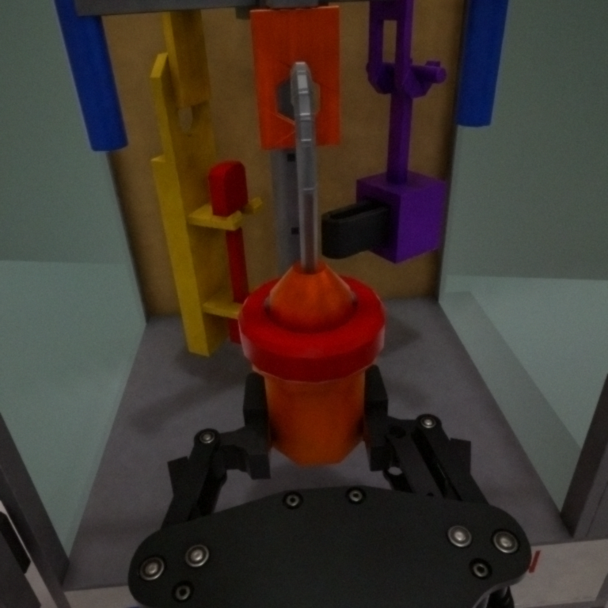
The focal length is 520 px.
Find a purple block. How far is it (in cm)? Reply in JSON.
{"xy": [420, 216], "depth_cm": 24.3}
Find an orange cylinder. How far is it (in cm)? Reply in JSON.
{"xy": [312, 302], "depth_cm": 13.7}
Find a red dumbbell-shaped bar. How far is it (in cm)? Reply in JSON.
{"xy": [227, 196], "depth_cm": 21.7}
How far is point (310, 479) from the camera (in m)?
0.218
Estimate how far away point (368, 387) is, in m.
0.168
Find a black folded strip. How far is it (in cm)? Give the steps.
Location: (345, 232)
Endpoints: (321, 239), (390, 218)
Size in pixels = sqrt((390 - 321)^2 + (239 - 218)^2) = 72 px
Physical size ≈ 3.4 cm
Distance from the camera = focal length * physical size / size in pixels = 520 * 3.4 / 72 = 24.6 cm
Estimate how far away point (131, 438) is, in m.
0.242
